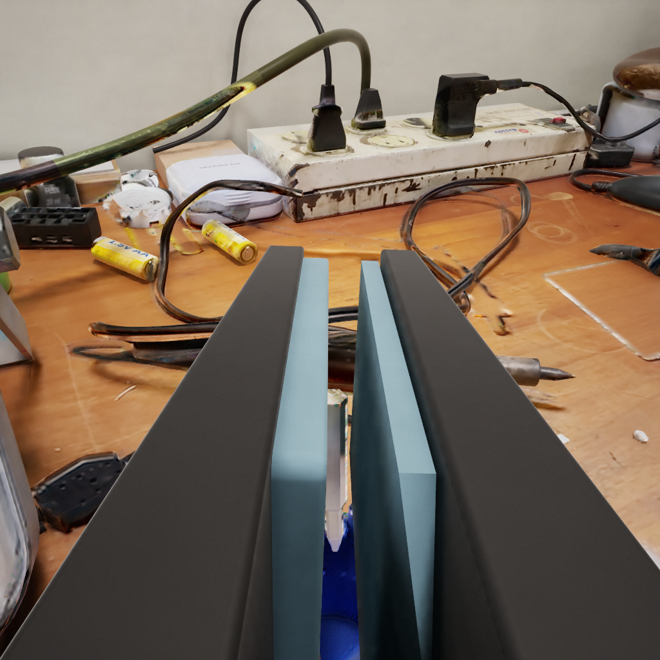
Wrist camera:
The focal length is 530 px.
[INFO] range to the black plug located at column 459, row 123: 408 millimetres.
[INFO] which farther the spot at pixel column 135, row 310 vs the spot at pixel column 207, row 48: The spot at pixel column 207, row 48.
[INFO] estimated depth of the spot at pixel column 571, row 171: 481 millimetres.
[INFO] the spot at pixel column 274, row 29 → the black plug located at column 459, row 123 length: 177 millimetres.
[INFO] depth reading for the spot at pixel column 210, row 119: 462 millimetres.
